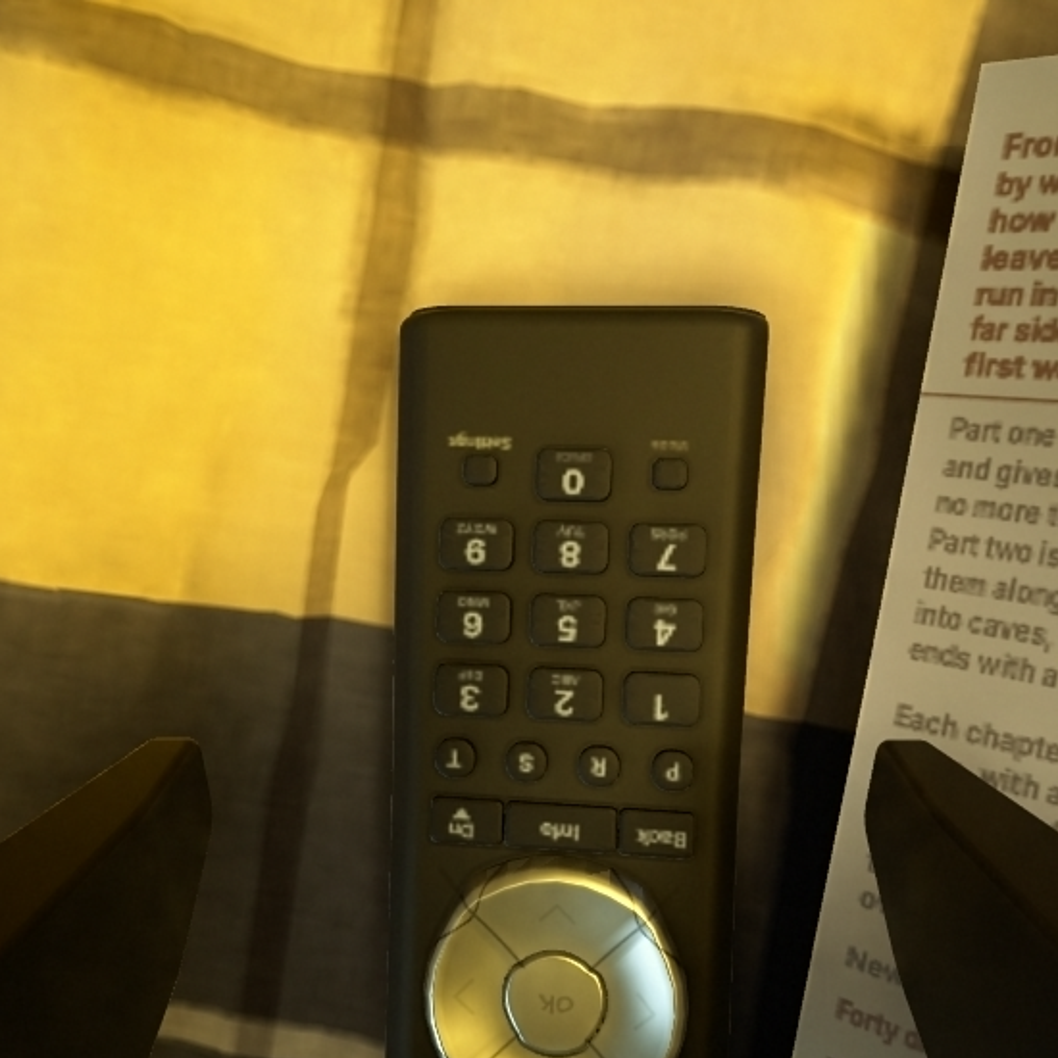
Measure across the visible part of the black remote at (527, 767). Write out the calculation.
Real span ≈ 4.7 cm
Opposite edges: (392, 764), (740, 772)
Apparent span = sqrt((740 - 392)^2 + (772 - 764)^2) = 348 px
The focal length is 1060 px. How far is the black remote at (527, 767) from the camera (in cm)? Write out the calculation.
Depth = focal length * real span / apparent span = 1060 * 4.7 / 348 = 14.3 cm
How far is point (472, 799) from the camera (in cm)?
14.1
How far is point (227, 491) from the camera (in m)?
0.157
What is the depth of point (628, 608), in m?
0.137
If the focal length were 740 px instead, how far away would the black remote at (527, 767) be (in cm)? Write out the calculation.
Depth = focal length * real span / apparent span = 740 * 4.7 / 348 = 10.0 cm
